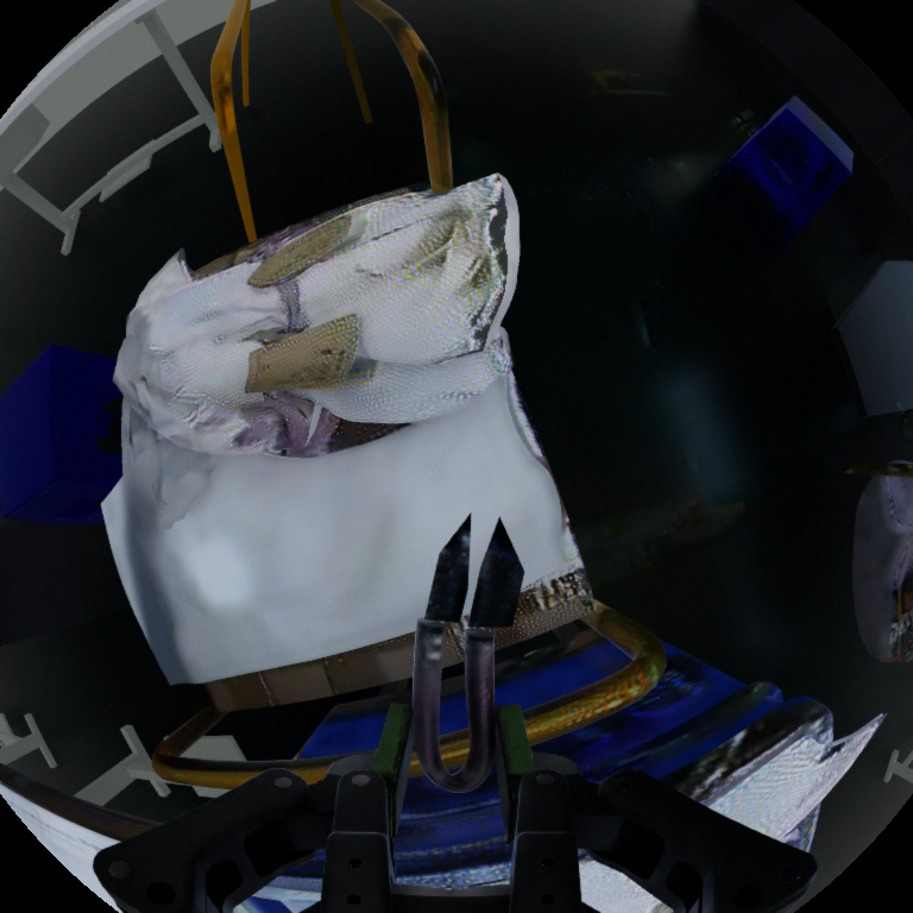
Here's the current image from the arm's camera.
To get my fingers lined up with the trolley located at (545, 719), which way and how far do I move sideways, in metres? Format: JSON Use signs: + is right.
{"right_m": 0.06}
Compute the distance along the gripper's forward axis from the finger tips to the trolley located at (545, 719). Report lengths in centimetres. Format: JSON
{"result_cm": 11}
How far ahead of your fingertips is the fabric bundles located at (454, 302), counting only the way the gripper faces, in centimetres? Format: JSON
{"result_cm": 17}
